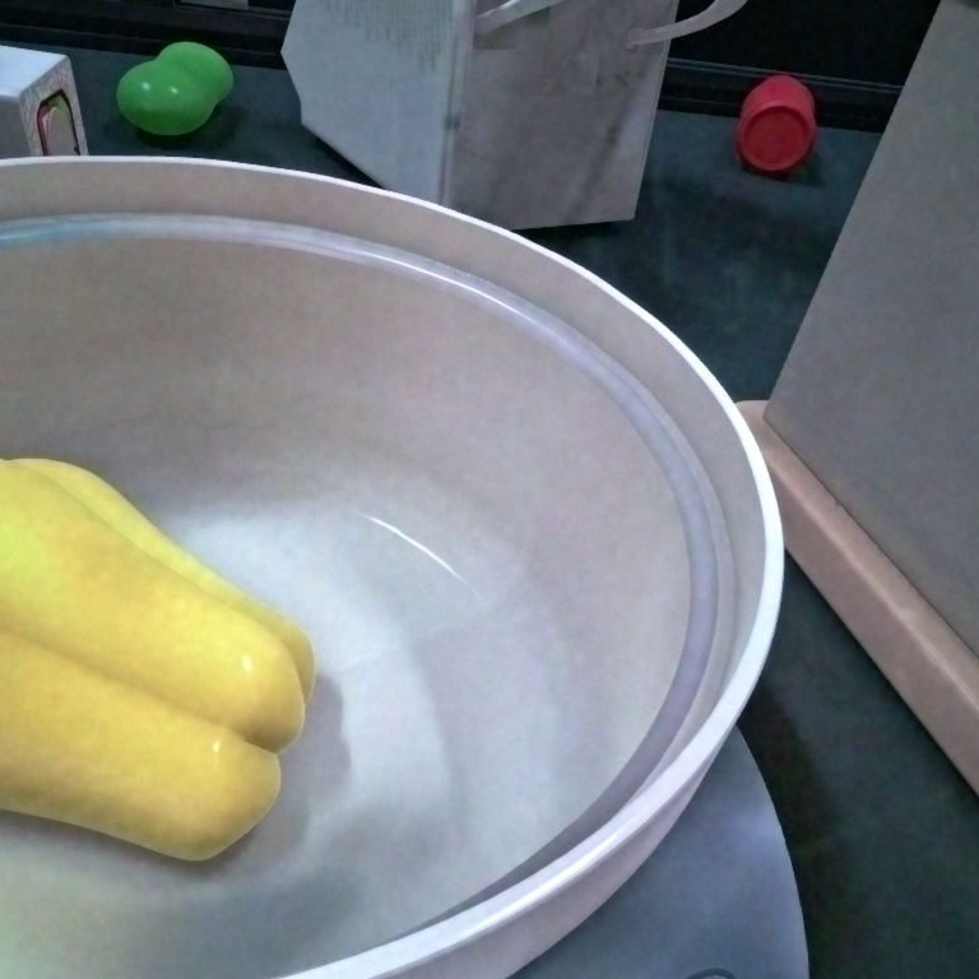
(1) For my depth test, please say which of the green toy pepper and the red bottle is the farther object.
Solution: The red bottle is farther.
(2) Is the width of the green toy pepper above 0.06 metres? Yes or no?
Solution: No.
